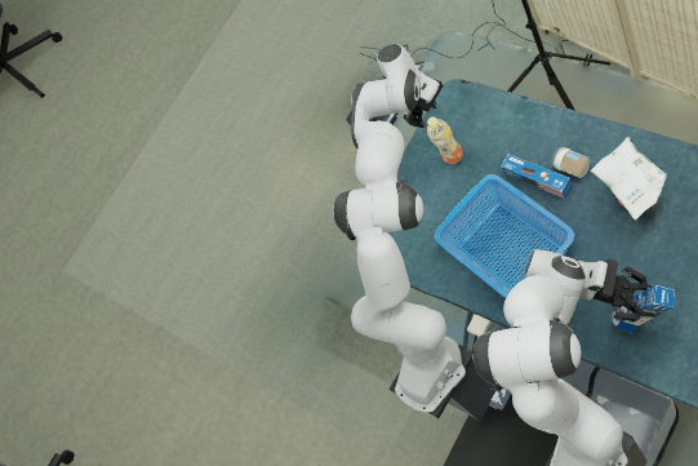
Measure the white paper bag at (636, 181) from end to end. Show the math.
Actual span ~ 18.6 cm
Edges: (611, 153), (655, 202)
Span in the image = sqrt((655 - 611)**2 + (202 - 153)**2) = 66 px
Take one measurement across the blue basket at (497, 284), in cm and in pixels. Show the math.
Actual span ~ 27.5 cm
Edges: (474, 273), (534, 200)
Span in the image = sqrt((534 - 474)**2 + (273 - 200)**2) = 94 px
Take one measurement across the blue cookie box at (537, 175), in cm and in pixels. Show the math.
Actual span ~ 22.3 cm
Edges: (503, 162), (570, 189)
Span in the image = sqrt((570 - 503)**2 + (189 - 162)**2) = 72 px
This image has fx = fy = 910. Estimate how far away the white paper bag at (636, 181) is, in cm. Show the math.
Depth = focal length * actual span / span in the image = 910 * 18.6 / 66 = 256.5 cm
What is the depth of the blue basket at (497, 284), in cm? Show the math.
Depth = focal length * actual span / span in the image = 910 * 27.5 / 94 = 266.2 cm
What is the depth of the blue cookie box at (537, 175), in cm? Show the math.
Depth = focal length * actual span / span in the image = 910 * 22.3 / 72 = 281.8 cm
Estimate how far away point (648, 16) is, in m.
3.22
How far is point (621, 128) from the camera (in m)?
2.76
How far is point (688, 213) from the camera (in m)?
2.57
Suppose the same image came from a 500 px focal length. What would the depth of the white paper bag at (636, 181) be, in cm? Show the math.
Depth = focal length * actual span / span in the image = 500 * 18.6 / 66 = 140.9 cm
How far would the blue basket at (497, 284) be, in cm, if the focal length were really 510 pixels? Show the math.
Depth = focal length * actual span / span in the image = 510 * 27.5 / 94 = 149.2 cm
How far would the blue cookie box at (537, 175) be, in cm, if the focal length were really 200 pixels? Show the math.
Depth = focal length * actual span / span in the image = 200 * 22.3 / 72 = 61.9 cm
